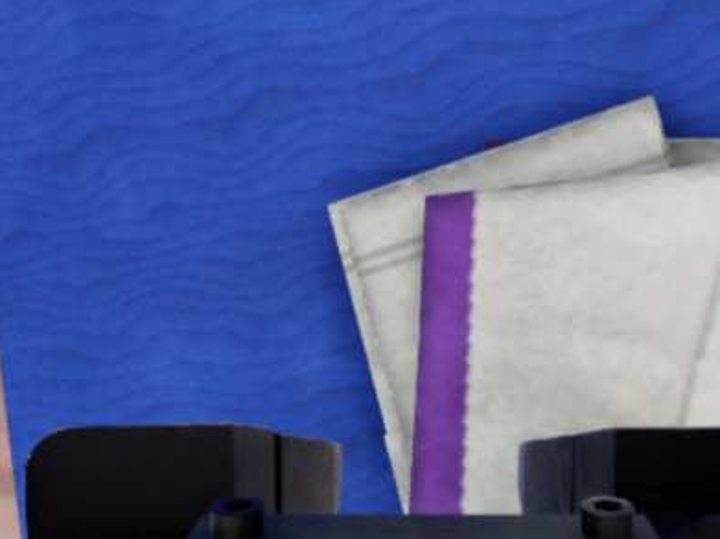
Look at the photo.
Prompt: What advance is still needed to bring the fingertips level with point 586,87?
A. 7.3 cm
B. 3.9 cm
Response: B.

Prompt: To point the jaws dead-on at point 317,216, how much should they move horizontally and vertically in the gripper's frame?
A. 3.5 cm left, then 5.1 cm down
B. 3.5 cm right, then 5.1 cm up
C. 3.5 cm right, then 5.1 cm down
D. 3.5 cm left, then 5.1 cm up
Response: D.

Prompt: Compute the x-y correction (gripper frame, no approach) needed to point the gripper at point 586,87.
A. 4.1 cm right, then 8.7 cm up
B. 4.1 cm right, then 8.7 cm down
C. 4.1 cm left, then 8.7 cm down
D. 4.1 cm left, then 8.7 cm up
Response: A.

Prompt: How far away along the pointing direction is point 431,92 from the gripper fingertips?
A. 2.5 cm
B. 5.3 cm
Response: B.

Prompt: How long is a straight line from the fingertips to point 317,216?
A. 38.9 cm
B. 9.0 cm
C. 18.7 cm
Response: B.

